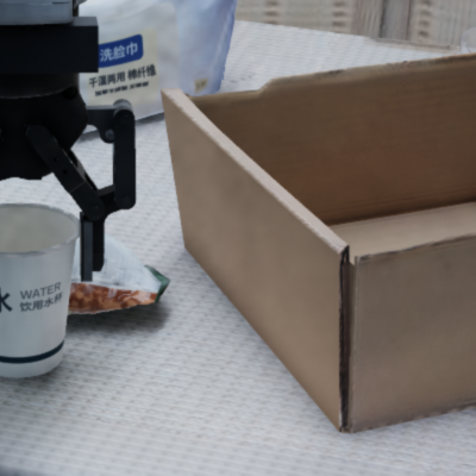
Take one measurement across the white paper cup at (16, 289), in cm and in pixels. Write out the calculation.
True size ≈ 10.5 cm
Edge pixels: (16, 202), (16, 378)
Apparent size = 378 - 202 = 176 px
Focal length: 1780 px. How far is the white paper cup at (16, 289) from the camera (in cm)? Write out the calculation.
Depth = focal length × true size / apparent size = 1780 × 10.5 / 176 = 106.2 cm
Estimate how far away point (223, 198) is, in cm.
109.9
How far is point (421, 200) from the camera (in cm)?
124.5
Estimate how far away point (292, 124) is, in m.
1.196
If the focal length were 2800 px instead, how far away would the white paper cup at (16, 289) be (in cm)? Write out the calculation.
Depth = focal length × true size / apparent size = 2800 × 10.5 / 176 = 167.0 cm
